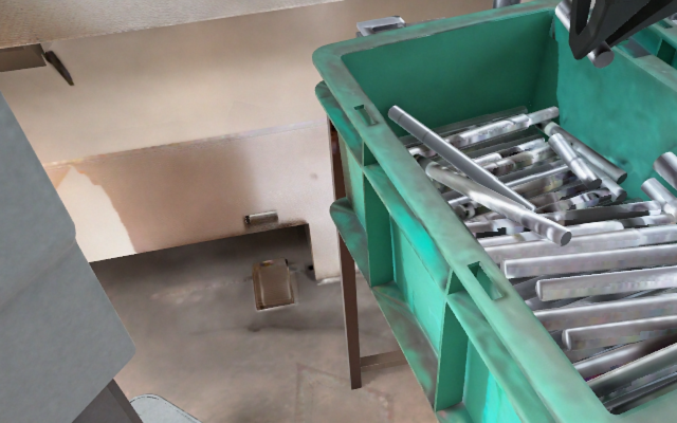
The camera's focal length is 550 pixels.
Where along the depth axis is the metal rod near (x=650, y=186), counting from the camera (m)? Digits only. 0.342
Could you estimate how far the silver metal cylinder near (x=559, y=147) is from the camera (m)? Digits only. 0.390
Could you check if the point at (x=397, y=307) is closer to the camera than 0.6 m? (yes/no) yes
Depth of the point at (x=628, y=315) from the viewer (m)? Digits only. 0.280
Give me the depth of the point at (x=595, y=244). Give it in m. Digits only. 0.307
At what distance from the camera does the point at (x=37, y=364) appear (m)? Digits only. 0.307
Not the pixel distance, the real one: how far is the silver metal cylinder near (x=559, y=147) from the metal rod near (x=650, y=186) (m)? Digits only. 0.068
